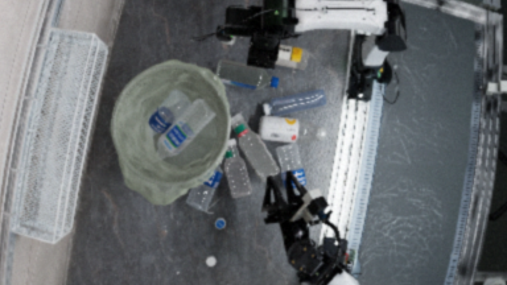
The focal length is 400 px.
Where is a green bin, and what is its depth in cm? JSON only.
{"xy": [134, 145], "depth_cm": 94.7}
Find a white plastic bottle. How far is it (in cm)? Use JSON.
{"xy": [289, 127], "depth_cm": 108.9}
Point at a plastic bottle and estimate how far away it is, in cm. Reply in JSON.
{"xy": [299, 54], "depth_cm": 113.0}
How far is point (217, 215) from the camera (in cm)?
112.0
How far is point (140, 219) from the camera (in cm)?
111.9
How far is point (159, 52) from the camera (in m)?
1.20
